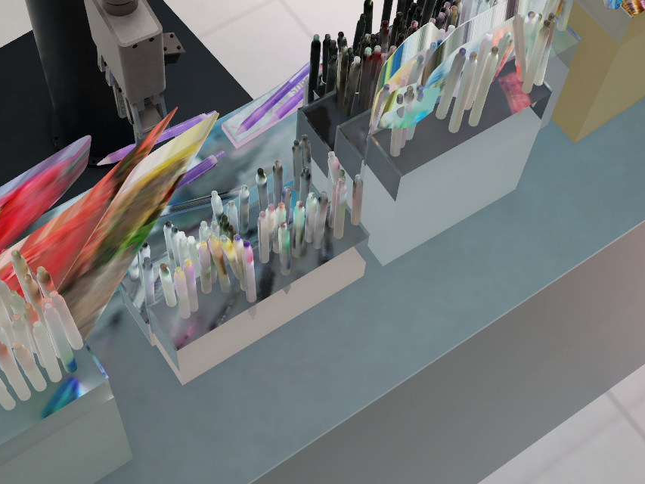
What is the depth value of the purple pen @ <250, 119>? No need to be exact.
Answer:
Approximately 52 inches
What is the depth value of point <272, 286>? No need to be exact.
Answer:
Approximately 45 inches
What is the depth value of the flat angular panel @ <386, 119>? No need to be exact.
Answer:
Approximately 41 inches
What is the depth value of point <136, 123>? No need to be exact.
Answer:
Approximately 47 inches
